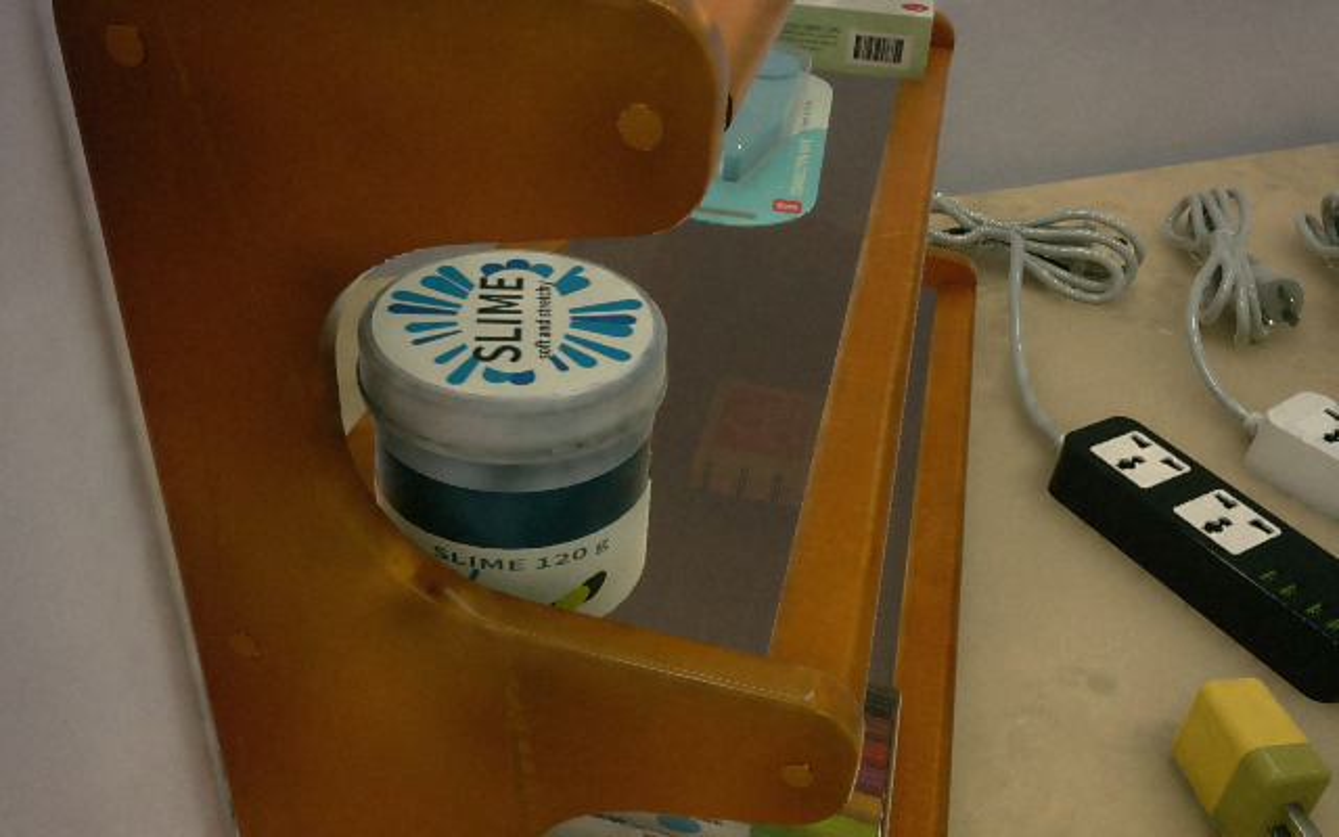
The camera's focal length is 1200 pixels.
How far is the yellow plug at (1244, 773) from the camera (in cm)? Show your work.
Actual size: about 4.4 cm
Endpoints: (1203, 805), (1300, 731)
Size in the image = sqrt((1300 - 1203)^2 + (805 - 731)^2) = 122 px
Distance = focal length * actual size / size in the image = 1200 * 4.4 / 122 = 43.3 cm
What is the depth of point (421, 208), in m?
0.194
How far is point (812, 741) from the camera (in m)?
0.243
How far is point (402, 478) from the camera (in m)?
0.251
